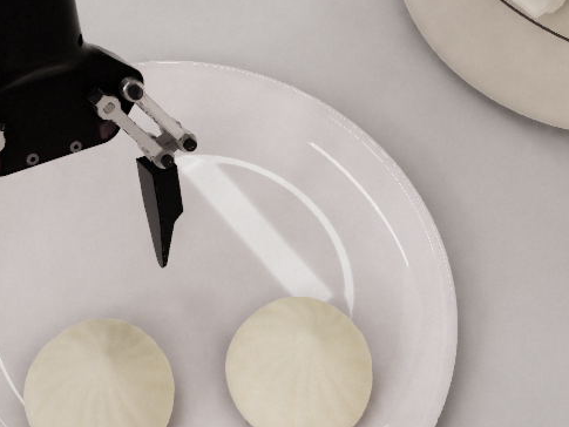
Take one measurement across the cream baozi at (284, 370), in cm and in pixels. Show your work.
Physical size ≈ 8.0 cm
Edge pixels: (225, 370), (371, 370)
Size in the image = 371 - 225 = 146 px
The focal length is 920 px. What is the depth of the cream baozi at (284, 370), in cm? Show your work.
Distance = focal length × physical size / size in the image = 920 × 8.0 / 146 = 50.4 cm
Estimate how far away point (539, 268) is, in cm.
61.2
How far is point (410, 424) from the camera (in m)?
0.512
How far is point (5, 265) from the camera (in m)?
0.538
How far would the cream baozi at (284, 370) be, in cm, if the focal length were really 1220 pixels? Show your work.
Distance = focal length × physical size / size in the image = 1220 × 8.0 / 146 = 66.8 cm
